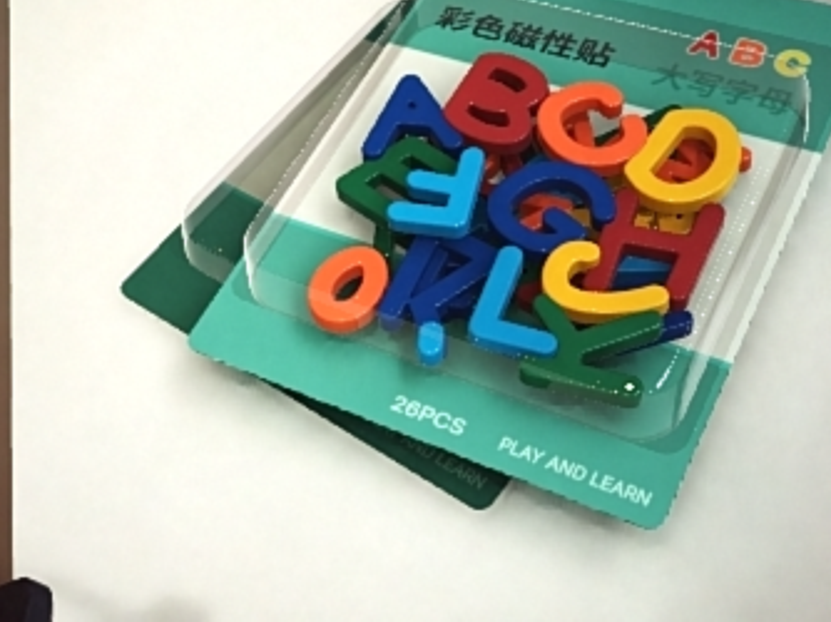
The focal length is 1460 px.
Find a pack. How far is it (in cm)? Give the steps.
Pixel: (491, 133)
Endpoints: (338, 99), (765, 282)
Apparent size = √((765 − 338)² + (282 − 99)²) = 465 px
True size ≈ 12.7 cm
Depth = focal length × true size ÷ apparent size = 1460 × 12.7 ÷ 465 = 39.9 cm
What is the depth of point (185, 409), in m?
0.419
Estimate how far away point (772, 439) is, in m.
0.378
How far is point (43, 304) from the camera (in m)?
0.456
